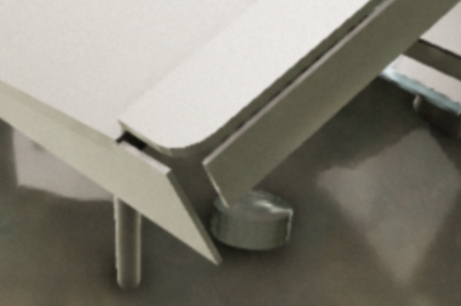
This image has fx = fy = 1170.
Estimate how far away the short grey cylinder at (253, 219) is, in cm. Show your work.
Real size: about 3.4 cm
Endpoints: (212, 216), (290, 223)
Size in pixels = sqrt((290 - 212)^2 + (223 - 216)^2) = 78 px
Depth = focal length * real size / size in pixels = 1170 * 3.4 / 78 = 51.0 cm
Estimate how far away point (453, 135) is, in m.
0.56
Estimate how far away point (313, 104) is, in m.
0.36
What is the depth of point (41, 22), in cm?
44.5
